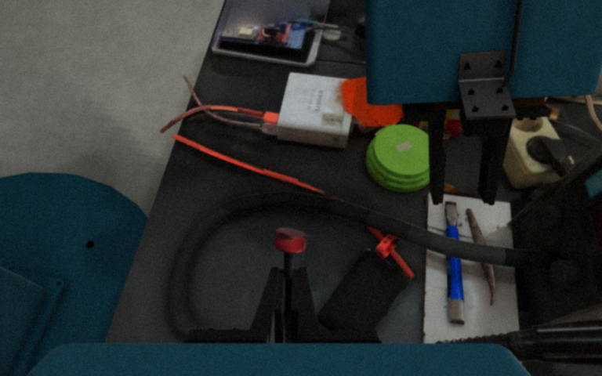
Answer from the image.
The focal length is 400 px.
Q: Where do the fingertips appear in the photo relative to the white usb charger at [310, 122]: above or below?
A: below
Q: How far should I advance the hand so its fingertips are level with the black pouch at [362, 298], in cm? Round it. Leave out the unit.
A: 17
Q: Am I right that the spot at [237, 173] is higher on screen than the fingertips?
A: yes
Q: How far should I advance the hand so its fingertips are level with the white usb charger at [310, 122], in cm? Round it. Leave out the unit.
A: 29
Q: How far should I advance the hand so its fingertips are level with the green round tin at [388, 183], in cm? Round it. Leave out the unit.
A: 25
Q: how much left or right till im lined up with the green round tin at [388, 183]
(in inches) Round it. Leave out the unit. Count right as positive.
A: +4
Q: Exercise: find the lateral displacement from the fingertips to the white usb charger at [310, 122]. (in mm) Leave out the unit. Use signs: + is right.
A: +17
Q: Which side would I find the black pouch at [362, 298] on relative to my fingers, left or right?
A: right
